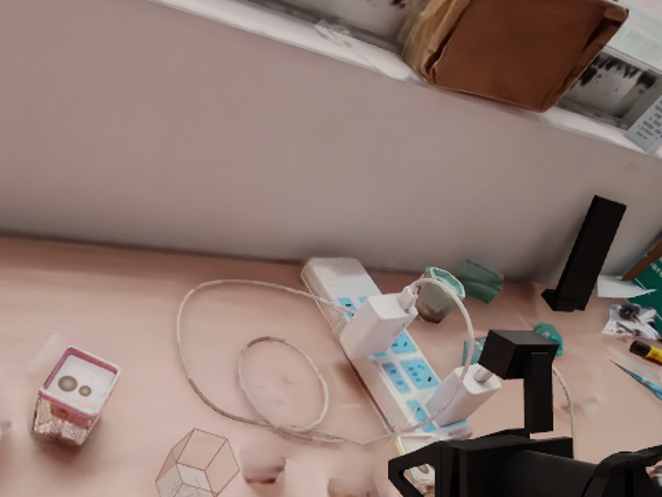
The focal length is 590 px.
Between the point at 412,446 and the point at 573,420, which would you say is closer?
the point at 412,446

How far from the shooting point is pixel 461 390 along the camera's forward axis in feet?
1.65

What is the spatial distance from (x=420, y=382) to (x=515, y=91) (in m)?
0.32

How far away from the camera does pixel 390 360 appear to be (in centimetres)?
56.1

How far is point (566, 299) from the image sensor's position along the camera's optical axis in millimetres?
865

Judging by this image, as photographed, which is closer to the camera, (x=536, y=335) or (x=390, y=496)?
(x=536, y=335)

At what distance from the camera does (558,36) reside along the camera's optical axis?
615 mm

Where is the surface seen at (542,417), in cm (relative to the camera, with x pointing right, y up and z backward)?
(12.9, -10.5, -36.3)

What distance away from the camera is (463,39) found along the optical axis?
566 millimetres

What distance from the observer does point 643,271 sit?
3.205 feet

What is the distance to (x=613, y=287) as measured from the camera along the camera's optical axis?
935mm

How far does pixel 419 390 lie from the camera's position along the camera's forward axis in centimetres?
54.8

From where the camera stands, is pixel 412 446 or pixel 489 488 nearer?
pixel 489 488

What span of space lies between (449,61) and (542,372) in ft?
1.08

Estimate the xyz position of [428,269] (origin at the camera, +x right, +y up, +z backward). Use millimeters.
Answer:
(109, -25, -671)

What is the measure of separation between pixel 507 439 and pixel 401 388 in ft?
0.50

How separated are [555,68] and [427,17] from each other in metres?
0.16
